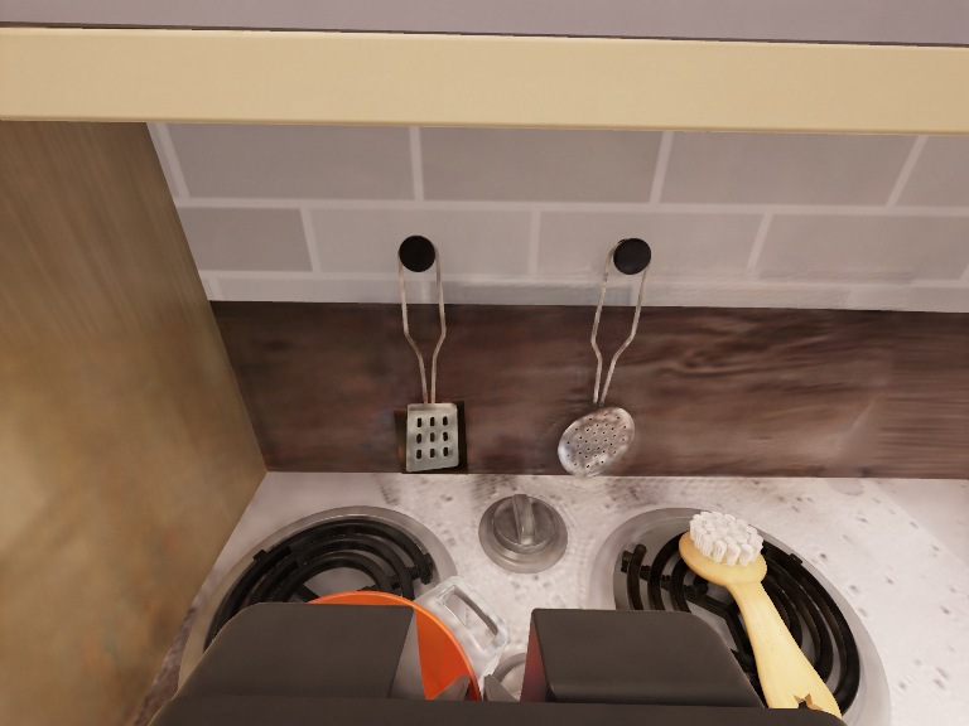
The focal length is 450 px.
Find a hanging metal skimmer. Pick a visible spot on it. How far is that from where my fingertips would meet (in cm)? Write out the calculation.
Where the fingertips would meet: pixel (475, 687), depth ≈ 13.8 cm
Hanging metal skimmer: pixel (569, 463), depth ≈ 28.3 cm
Ahead = object depth - fingertip depth = 28.3 - 13.8 = 14.5 cm
Right of the fingertips ≈ 5.7 cm
Down from the fingertips ≈ -3.7 cm
Distance = √(ahead² + right² + down²) = √(14.5² + 5.7² + (-3.7)²) = 16.0 cm
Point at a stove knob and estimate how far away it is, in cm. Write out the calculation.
Location: (531, 530)
Edges: (492, 524), (553, 524)
Size in pixels = 553 - 492 = 61 px
True size ≈ 3.7 cm
Distance from the camera = focal length · true size / size in pixels = 450 · 3.7 / 61 = 27.3 cm
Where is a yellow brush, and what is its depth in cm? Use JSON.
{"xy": [786, 672], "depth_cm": 18.8}
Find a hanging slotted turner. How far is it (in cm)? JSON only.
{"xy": [438, 409], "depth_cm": 27.2}
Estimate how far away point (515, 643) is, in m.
0.222
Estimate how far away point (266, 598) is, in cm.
22.7
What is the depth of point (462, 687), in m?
0.115
